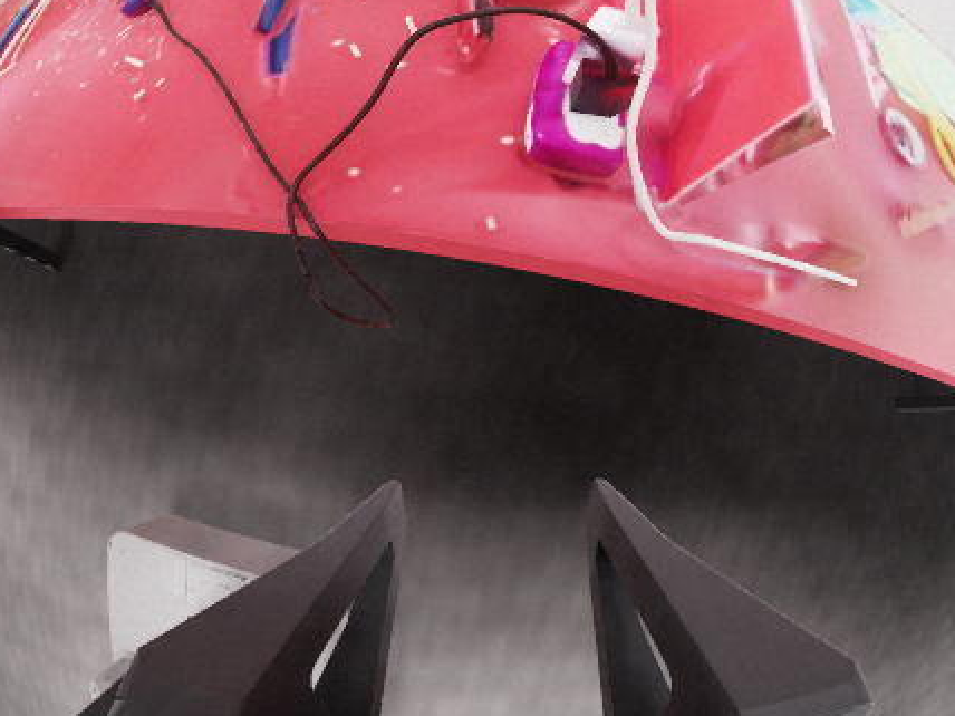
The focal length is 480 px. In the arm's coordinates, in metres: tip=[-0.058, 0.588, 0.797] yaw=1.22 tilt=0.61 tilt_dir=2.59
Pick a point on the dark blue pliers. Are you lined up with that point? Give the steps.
Dark blue pliers: at (273, 7)
Spot straight below the gripper: (441, 426)
Error right in the image ~ -0.157 m
Error up in the image ~ 0.305 m
Image right, in the arm's axes = (cos(yaw), sin(yaw)) = (cos(1.22), sin(1.22)) = (0.344, 0.939)
Image up, in the arm's axes = (-sin(yaw), cos(yaw)) = (-0.939, 0.344)
Move = error right * image right + error up * image up = -0.157 * (0.344, 0.939) + 0.305 * (-0.939, 0.344) = (-0.340, -0.043) m
Goal = tip + move = (-0.058, 0.588) + (-0.340, -0.043) = (-0.398, 0.545) m
Distance to move = sqrt((-0.340)**2 + (-0.043)**2) = 0.343 m
Lined up (within 0.02 m)? 0.343 >= 0.02, so no
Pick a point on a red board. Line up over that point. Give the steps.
Red board: at (764, 110)
Spot straight below the gripper: (441, 426)
Error right in the image ~ 0.142 m
Error up in the image ~ 0.181 m
Image right, in the arm's axes = (cos(yaw), sin(yaw)) = (cos(1.22), sin(1.22)) = (0.344, 0.939)
Image up, in the arm's axes = (-sin(yaw), cos(yaw)) = (-0.939, 0.344)
Move = error right * image right + error up * image up = 0.142 * (0.344, 0.939) + 0.181 * (-0.939, 0.344) = (-0.121, 0.196) m
Goal = tip + move = (-0.058, 0.588) + (-0.121, 0.196) = (-0.179, 0.784) m
Distance to move = sqrt((-0.121)**2 + 0.196**2) = 0.230 m
Lined up before moving (within 0.02 m)? 0.230 >= 0.02, so no
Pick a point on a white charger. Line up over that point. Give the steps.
White charger: at (625, 30)
Spot straight below the gripper: (441, 426)
Error right in the image ~ 0.073 m
Error up in the image ~ 0.231 m
Image right, in the arm's axes = (cos(yaw), sin(yaw)) = (cos(1.22), sin(1.22)) = (0.344, 0.939)
Image up, in the arm's axes = (-sin(yaw), cos(yaw)) = (-0.939, 0.344)
Move = error right * image right + error up * image up = 0.073 * (0.344, 0.939) + 0.231 * (-0.939, 0.344) = (-0.192, 0.148) m
Goal = tip + move = (-0.058, 0.588) + (-0.192, 0.148) = (-0.250, 0.736) m
Distance to move = sqrt((-0.192)**2 + 0.148**2) = 0.242 m
Lined up before moving (within 0.02 m)? 0.242 >= 0.02, so no
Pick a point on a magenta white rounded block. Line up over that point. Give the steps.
Magenta white rounded block: at (592, 143)
Spot straight below the gripper: (441, 426)
Error right in the image ~ 0.068 m
Error up in the image ~ 0.184 m
Image right, in the arm's axes = (cos(yaw), sin(yaw)) = (cos(1.22), sin(1.22)) = (0.344, 0.939)
Image up, in the arm's axes = (-sin(yaw), cos(yaw)) = (-0.939, 0.344)
Move = error right * image right + error up * image up = 0.068 * (0.344, 0.939) + 0.184 * (-0.939, 0.344) = (-0.149, 0.127) m
Goal = tip + move = (-0.058, 0.588) + (-0.149, 0.127) = (-0.207, 0.715) m
Distance to move = sqrt((-0.149)**2 + 0.127**2) = 0.196 m
Lined up before moving (within 0.02 m)? 0.196 >= 0.02, so no
